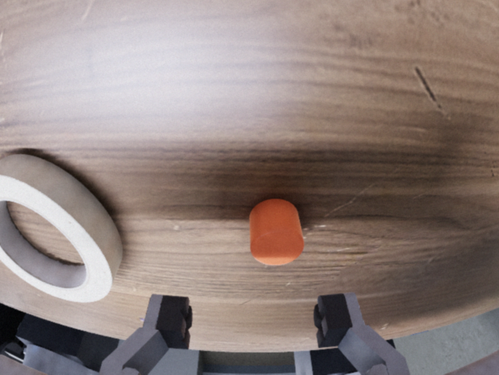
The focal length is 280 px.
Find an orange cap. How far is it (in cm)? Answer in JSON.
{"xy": [270, 248], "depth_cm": 13.4}
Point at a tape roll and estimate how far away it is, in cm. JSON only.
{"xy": [82, 213], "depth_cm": 13.2}
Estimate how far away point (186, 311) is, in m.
0.098
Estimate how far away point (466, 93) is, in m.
0.114
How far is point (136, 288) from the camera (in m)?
0.192
